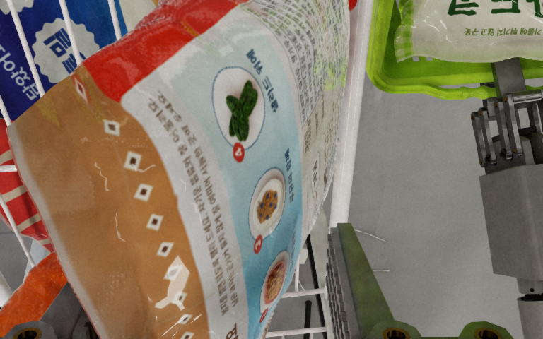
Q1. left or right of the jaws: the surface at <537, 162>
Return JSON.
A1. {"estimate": "right"}

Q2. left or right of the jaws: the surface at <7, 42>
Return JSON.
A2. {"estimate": "left"}

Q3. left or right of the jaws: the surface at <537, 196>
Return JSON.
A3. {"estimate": "right"}

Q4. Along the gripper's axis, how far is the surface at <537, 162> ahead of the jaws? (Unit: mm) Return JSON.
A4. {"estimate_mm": 301}

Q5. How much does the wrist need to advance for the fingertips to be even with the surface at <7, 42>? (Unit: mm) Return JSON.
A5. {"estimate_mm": 176}

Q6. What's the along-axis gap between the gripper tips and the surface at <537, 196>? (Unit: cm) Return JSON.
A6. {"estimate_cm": 27.0}

